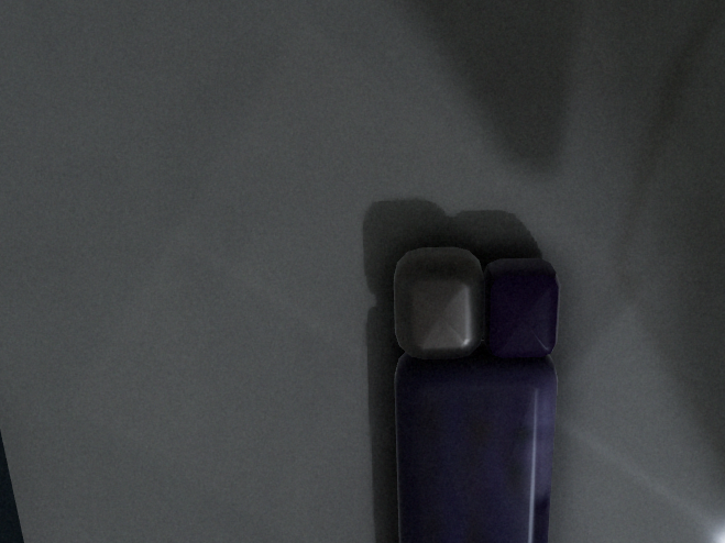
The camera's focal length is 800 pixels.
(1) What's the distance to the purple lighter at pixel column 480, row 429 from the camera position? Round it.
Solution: The depth is 0.11 meters.
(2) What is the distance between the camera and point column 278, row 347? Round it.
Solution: I'd estimate 0.12 meters.
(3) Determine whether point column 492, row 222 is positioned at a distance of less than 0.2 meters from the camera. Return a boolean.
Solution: true
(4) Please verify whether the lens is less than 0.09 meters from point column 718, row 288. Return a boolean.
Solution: false
